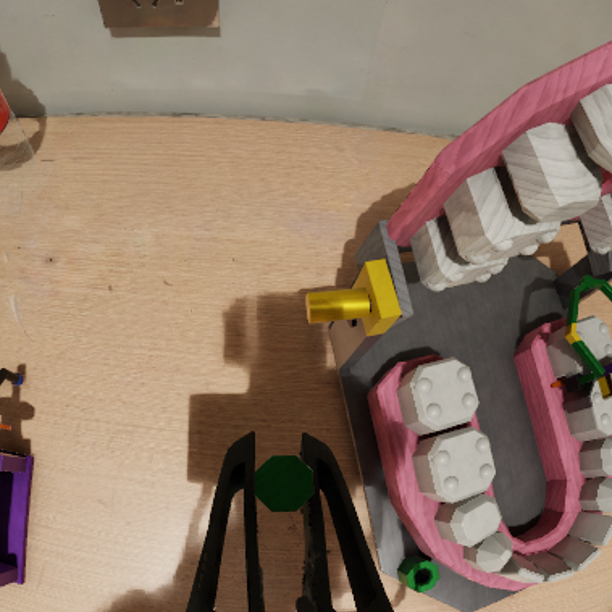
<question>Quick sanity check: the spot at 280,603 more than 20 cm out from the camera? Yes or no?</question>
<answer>yes</answer>
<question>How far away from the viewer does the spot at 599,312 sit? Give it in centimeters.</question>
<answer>Roughly 34.7 cm from the viewpoint.</answer>
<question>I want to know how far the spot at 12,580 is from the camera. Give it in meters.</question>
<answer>Somewhere near 0.217 m.</answer>
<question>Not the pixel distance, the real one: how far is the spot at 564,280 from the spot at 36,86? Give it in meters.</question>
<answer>It's about 0.476 m.</answer>
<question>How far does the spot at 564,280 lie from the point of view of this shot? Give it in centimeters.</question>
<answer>32.9 cm from the camera.</answer>
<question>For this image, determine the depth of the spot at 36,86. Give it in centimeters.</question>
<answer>Maybe 32.3 cm.</answer>
